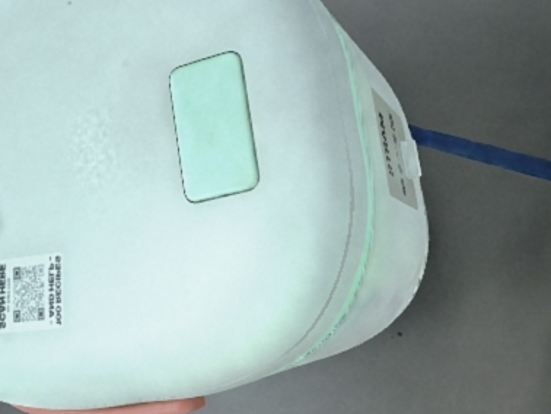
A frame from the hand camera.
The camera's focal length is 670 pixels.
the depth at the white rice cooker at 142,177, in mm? 219 millimeters
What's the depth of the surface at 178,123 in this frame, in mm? 215 millimeters
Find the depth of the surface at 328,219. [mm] 203 millimeters
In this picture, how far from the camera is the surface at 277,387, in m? 0.392 meters
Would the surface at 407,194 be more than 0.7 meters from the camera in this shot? No
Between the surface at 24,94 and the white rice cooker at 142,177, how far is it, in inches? 2.3 inches
